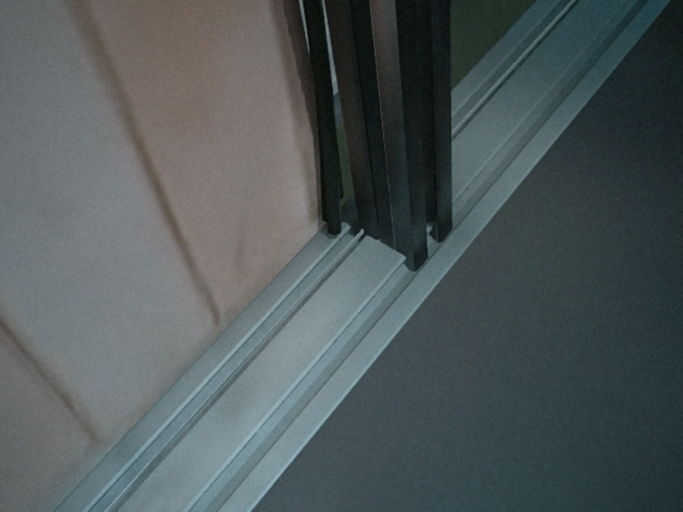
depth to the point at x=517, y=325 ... 324 mm
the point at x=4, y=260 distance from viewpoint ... 234 mm
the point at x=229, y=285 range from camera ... 327 mm
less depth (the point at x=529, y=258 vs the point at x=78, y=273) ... the point at x=78, y=273
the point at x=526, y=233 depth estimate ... 350 mm
